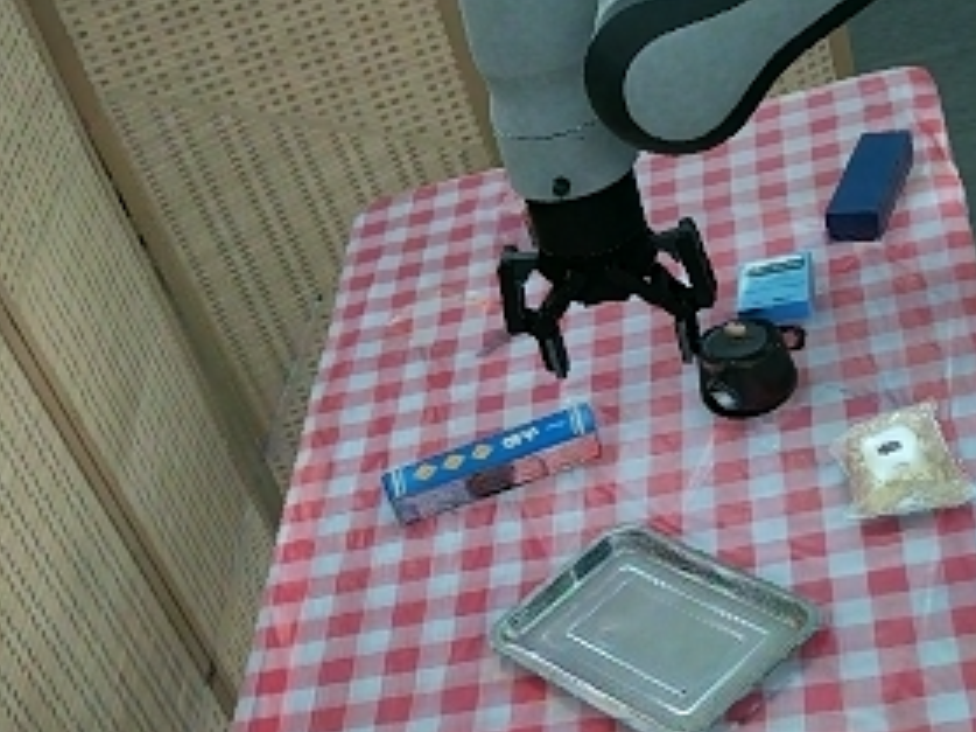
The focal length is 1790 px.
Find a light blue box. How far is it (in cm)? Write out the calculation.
Pixel: (764, 281)
Endpoints: (738, 287), (814, 287)
Size in pixels = 814 - 738 = 76 px
True size: about 8.0 cm
Distance = focal length * true size / size in pixels = 1790 * 8.0 / 76 = 188.4 cm
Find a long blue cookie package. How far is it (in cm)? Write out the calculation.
Pixel: (470, 485)
Endpoints: (378, 506), (604, 425)
Size in pixels = sqrt((604 - 378)^2 + (506 - 425)^2) = 240 px
True size: about 23.7 cm
Distance = focal length * true size / size in pixels = 1790 * 23.7 / 240 = 176.8 cm
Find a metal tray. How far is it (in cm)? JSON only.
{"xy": [746, 632], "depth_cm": 149.9}
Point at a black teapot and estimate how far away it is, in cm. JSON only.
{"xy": [753, 397], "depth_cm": 170.2}
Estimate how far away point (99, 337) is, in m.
2.228
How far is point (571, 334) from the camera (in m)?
1.933
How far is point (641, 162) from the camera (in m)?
2.173
